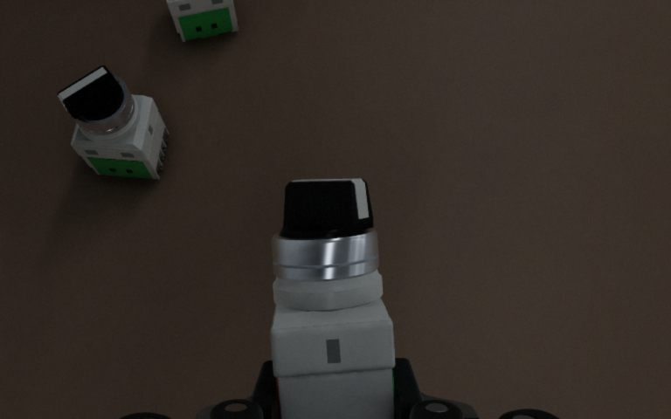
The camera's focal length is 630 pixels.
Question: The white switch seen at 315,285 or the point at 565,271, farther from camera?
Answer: the point at 565,271

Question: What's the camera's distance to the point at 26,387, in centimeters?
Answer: about 30.0 cm

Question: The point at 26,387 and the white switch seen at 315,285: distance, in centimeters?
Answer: about 21.1 cm

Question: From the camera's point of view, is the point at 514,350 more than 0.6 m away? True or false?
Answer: false

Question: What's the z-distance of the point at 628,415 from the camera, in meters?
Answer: about 0.298 m

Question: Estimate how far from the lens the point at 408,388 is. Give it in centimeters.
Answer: about 16.1 cm

